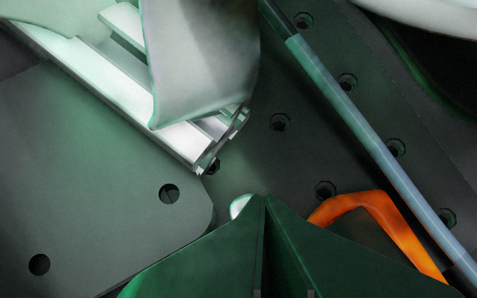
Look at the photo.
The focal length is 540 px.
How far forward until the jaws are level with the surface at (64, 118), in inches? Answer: 0.6 inches
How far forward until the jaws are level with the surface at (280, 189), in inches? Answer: 0.6 inches
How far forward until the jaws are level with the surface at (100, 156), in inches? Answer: 0.4 inches
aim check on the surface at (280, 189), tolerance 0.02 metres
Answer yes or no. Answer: Yes
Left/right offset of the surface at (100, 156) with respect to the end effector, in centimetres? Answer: Left 4.7 centimetres
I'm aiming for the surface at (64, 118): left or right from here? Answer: Left
